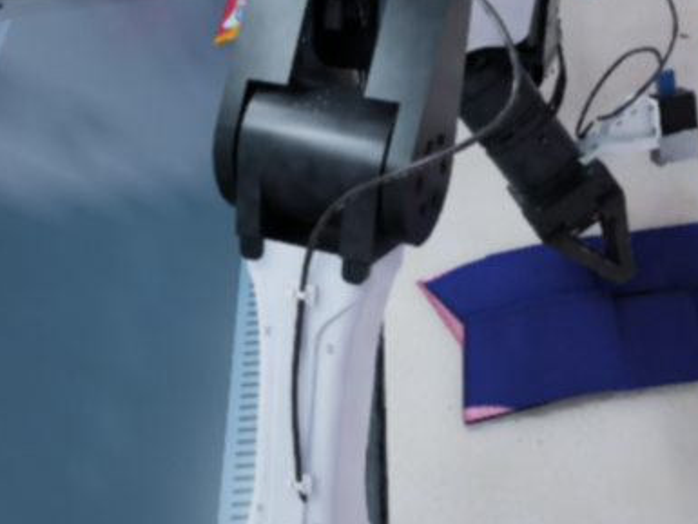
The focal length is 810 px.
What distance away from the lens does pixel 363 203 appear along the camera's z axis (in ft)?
1.105

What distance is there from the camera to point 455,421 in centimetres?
65.2

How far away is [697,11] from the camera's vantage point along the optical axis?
92.7 cm

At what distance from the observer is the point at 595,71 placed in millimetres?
891

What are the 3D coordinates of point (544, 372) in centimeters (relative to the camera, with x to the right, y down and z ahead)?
(15.7, 8.8, 64.2)

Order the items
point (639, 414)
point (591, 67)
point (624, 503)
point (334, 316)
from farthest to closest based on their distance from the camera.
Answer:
1. point (591, 67)
2. point (639, 414)
3. point (624, 503)
4. point (334, 316)

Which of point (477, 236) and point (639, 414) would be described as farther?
point (477, 236)

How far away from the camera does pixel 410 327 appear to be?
0.718 metres

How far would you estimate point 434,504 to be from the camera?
0.610m

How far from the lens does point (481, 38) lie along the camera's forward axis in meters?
0.456

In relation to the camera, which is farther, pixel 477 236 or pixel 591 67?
pixel 591 67

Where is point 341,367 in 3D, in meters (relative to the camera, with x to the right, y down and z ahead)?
(-0.003, 0.049, 0.374)

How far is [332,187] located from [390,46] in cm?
6.1

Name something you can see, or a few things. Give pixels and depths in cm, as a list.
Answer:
- navy blue folded fabric (550, 303): 65.6 cm

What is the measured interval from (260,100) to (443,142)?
0.081 meters

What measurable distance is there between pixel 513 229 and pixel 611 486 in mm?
268

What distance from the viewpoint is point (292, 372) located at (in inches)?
14.79

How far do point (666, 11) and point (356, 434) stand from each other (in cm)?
73.5
